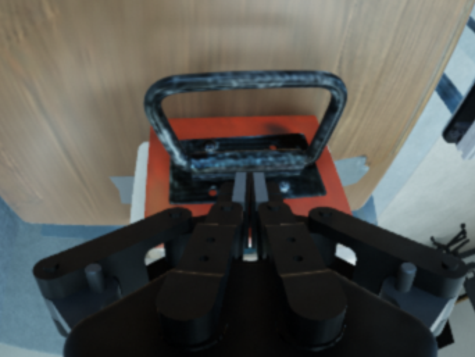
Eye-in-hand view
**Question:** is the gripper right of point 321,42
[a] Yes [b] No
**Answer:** [b] No

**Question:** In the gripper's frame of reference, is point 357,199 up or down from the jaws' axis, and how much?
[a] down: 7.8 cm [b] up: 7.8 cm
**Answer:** [a] down: 7.8 cm

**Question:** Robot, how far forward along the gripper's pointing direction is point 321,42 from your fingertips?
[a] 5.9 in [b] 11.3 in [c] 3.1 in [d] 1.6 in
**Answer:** [d] 1.6 in

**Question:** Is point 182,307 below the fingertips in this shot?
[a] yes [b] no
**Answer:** [a] yes

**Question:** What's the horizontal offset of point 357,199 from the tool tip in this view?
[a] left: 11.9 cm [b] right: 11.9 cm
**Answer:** [b] right: 11.9 cm

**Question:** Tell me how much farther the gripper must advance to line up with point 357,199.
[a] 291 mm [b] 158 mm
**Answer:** [b] 158 mm

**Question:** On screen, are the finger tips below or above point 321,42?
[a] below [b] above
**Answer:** [a] below

